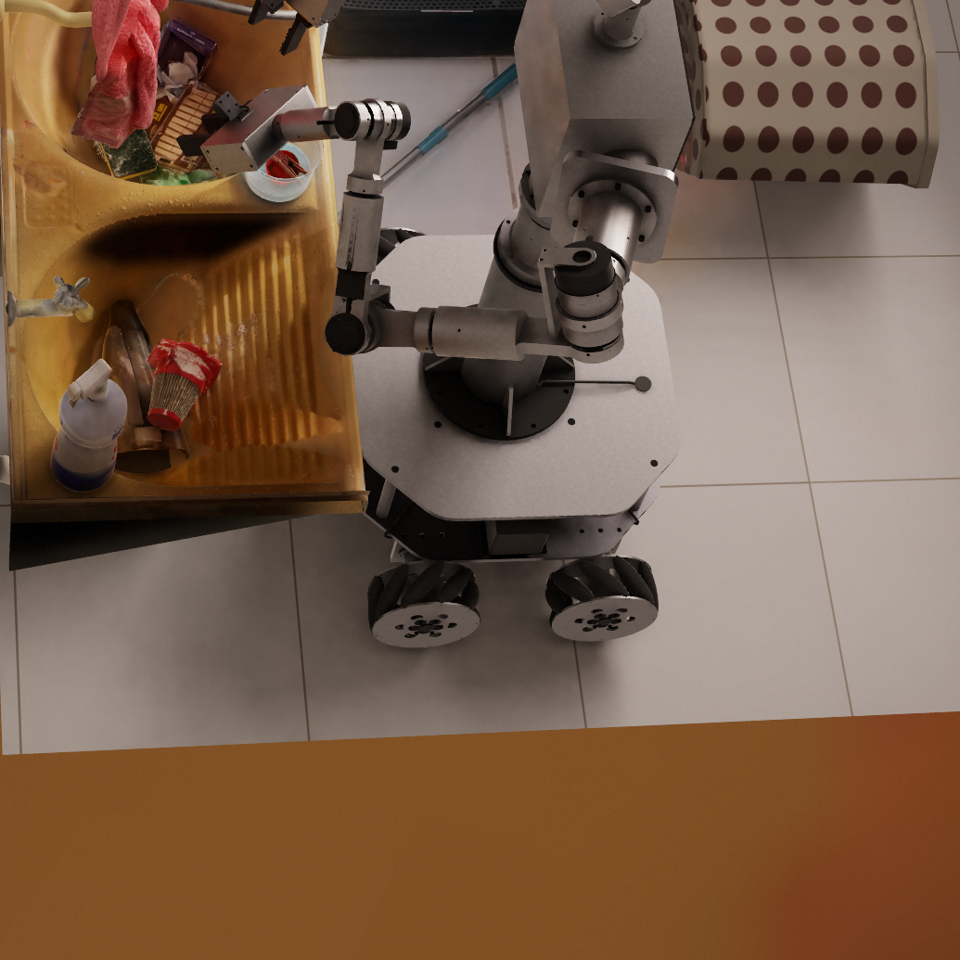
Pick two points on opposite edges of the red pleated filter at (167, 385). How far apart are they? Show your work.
True size ≈ 11.4 cm
Edge pixels: (148, 410), (199, 346)
Size in pixels = √((199 − 148)² + (410 − 346)²) = 82 px
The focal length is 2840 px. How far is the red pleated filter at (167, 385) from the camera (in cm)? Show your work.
Distance from the camera = focal length × true size / size in pixels = 2840 × 11.4 / 82 = 394.8 cm
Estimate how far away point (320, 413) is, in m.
3.921
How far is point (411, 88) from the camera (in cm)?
525.5
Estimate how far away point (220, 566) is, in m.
4.720
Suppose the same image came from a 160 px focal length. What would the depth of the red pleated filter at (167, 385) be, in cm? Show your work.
Distance from the camera = focal length × true size / size in pixels = 160 × 11.4 / 82 = 22.2 cm
